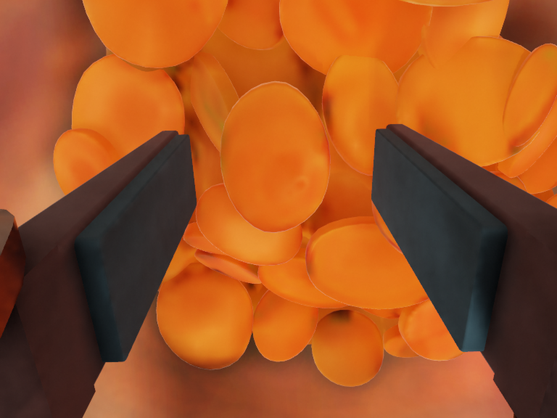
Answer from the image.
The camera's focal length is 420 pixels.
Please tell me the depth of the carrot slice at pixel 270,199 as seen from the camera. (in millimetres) 126 mm
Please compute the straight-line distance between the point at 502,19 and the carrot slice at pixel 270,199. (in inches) 3.5 in
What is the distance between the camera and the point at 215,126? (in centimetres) 13.9 cm
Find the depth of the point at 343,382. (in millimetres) 172 mm
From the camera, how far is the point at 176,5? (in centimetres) 12.7 cm
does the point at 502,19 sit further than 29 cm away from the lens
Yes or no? no
